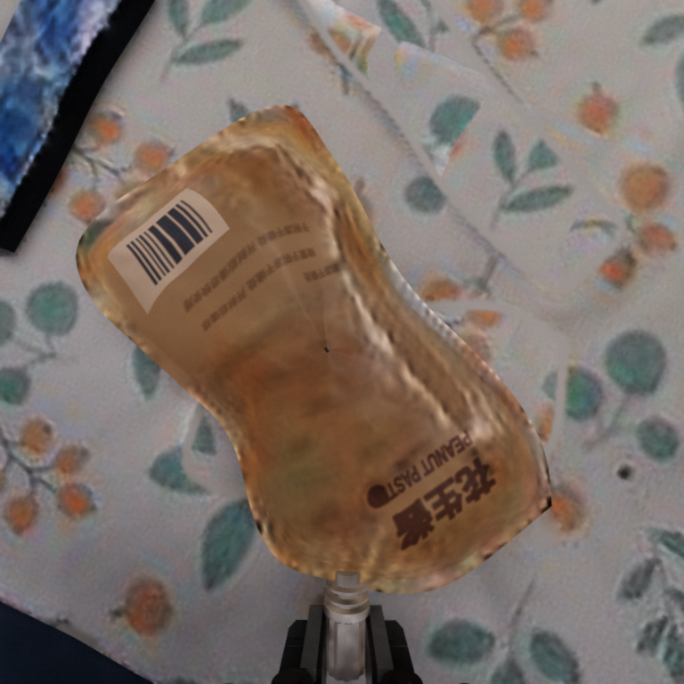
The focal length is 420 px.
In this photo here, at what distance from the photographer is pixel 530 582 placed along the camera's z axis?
8.79 inches

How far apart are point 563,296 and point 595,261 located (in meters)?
0.027

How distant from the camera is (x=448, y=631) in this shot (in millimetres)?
222

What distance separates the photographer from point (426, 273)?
9.21 inches

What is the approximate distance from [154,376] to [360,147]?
171 millimetres

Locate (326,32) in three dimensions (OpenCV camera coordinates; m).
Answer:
(-0.009, -0.178, 0.243)

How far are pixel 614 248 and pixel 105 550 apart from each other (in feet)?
1.056

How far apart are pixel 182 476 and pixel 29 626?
0.112m

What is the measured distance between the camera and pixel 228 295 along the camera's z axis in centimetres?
14.7

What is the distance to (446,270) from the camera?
0.768ft

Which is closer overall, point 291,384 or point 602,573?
point 291,384

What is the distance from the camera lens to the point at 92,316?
23.3 cm

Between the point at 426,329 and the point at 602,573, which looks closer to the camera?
the point at 426,329

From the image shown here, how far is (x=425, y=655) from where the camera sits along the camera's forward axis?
0.726ft

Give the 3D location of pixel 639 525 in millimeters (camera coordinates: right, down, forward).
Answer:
(158, 98, 225)

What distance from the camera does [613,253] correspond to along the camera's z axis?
23.4 cm
